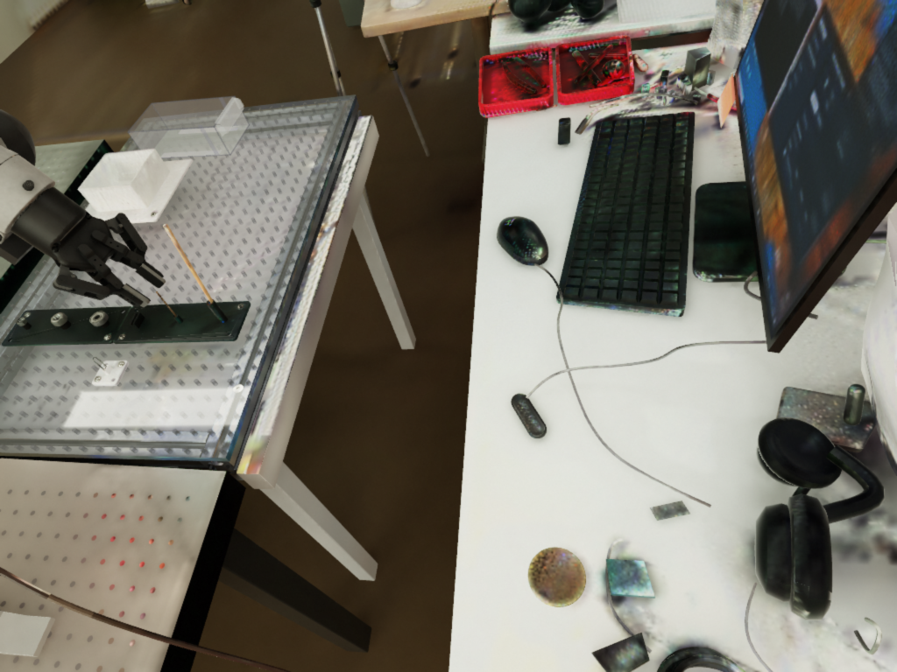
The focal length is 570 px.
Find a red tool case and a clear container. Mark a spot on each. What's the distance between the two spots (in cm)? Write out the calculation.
Red tool case: pixel (601, 66), depth ≈ 115.7 cm
Clear container: pixel (206, 136), depth ≈ 107.4 cm
Gap across the image ≈ 78.3 cm
Depth gap = 115.7 - 107.4 = 8.3 cm
Distance = sqrt(gap across the image^2 + depth gap^2) = sqrt(78.3^2 + 8.3^2) = 78.7 cm
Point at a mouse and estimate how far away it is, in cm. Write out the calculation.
Location: (519, 247)
Edge pixels: (508, 254), (538, 227)
Apparent size = sqrt((538 - 508)^2 + (254 - 227)^2) = 40 px
True size ≈ 6.1 cm
Depth = focal length * true size / apparent size = 570 * 6.1 / 40 = 86.9 cm
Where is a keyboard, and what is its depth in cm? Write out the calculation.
Location: (618, 196)
Edge pixels: (576, 208), (690, 214)
Apparent size = sqrt((690 - 576)^2 + (214 - 208)^2) = 114 px
True size ≈ 16.9 cm
Depth = focal length * true size / apparent size = 570 * 16.9 / 114 = 84.5 cm
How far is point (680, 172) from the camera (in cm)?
90.7
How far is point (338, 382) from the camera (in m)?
1.69
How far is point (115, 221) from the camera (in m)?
0.78
